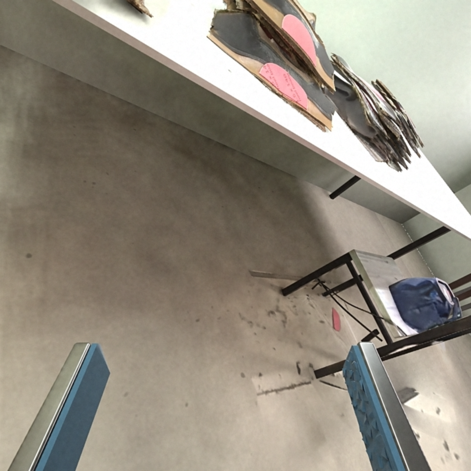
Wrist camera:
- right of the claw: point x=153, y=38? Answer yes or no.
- no
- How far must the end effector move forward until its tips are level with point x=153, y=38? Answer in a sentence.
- In the pointing direction, the distance still to close between the jaws and point x=153, y=38 is 42.5 centimetres.
